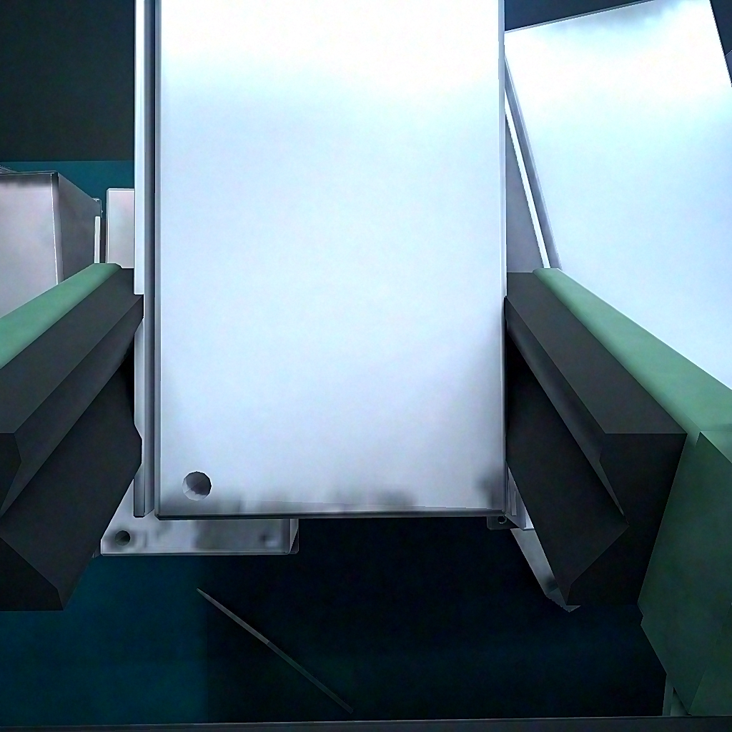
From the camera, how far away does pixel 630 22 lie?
13.6 centimetres

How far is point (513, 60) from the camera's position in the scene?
135 millimetres

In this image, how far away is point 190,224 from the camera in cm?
8.5

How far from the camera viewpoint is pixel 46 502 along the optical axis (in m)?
0.063

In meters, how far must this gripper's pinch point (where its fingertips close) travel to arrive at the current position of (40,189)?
0.108

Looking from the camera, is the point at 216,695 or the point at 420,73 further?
the point at 216,695

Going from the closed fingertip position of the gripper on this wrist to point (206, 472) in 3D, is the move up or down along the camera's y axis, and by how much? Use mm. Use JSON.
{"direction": "down", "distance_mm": 23}

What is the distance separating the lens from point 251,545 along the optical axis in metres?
0.161

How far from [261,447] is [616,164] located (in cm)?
10.4

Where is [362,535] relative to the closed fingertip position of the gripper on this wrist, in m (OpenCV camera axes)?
(0.005, 0.089, 0.183)

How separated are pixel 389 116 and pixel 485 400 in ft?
0.142

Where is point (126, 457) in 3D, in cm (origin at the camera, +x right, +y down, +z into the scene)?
(-3.2, 1.2, 7.9)

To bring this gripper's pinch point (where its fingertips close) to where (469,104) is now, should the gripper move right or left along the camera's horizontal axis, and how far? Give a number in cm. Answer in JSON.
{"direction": "right", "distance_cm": 2.1}

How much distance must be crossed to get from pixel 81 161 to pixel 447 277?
0.269 meters

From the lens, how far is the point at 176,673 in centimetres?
28.6

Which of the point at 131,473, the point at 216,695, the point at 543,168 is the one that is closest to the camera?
the point at 131,473

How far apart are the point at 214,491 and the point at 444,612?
0.235m

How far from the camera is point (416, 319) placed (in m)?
0.085

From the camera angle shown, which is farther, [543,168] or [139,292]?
[543,168]

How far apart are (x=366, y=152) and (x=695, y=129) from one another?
0.093 meters

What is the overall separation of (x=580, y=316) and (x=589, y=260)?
6.1 cm

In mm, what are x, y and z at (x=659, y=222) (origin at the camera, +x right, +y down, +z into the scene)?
(66, -32, 135)

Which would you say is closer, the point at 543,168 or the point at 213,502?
the point at 213,502

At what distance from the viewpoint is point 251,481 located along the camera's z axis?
84 mm

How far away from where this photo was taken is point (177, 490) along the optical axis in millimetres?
84

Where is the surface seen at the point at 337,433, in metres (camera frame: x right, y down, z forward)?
(-0.004, 0.010, 0.085)

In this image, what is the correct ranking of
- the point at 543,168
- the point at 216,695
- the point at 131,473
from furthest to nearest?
1. the point at 216,695
2. the point at 543,168
3. the point at 131,473
